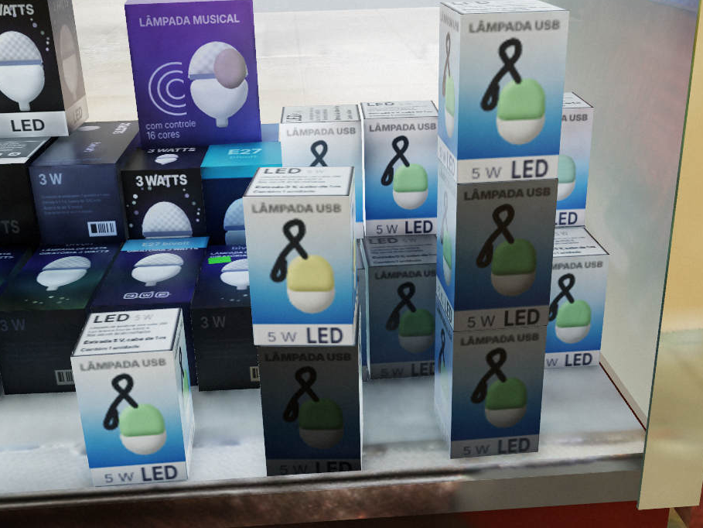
> Give me the range from the camera to the led bulb box at (472,415). Answer in mm.
553 millimetres
> For the log: distance between the purple lamp box at (216,55) and the black bulb box at (24,86)? Answer in mm.
176 millimetres
> depth of the black bulb box at (24,86)
Answer in mm.
775 millimetres
> Can you estimate how far pixel (107,243) is from the led bulb box at (472,415)? Answer in mm.
366 millimetres
> 310 millimetres — is pixel (0,315) closer than that to the camera? Yes or no?
No
> Estimate how far from the lens the purple lamp box at (216,55) is. Answer in mm.
771 millimetres
